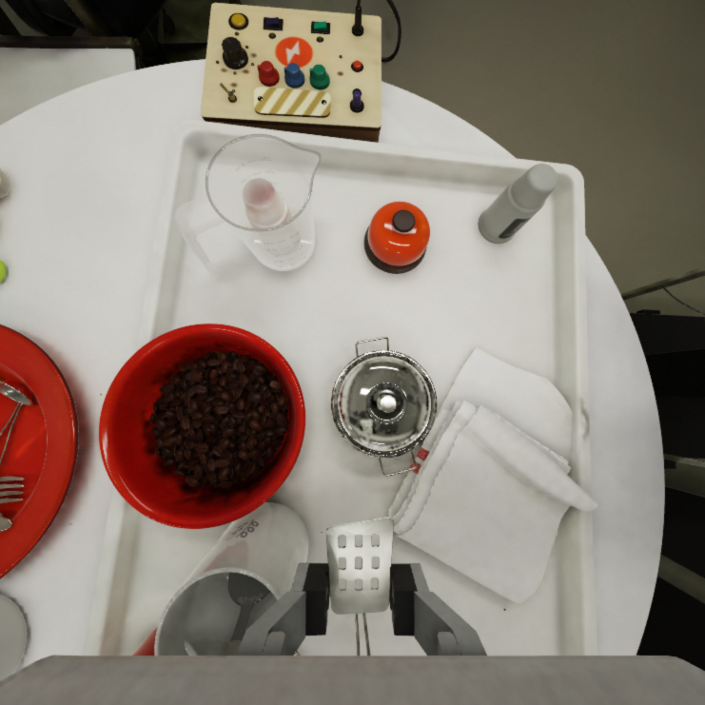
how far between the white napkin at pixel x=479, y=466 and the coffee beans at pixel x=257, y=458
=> 20.6 centimetres.
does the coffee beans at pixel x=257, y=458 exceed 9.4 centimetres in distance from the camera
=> Yes.
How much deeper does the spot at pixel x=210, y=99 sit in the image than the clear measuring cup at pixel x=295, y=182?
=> 4.1 centimetres.
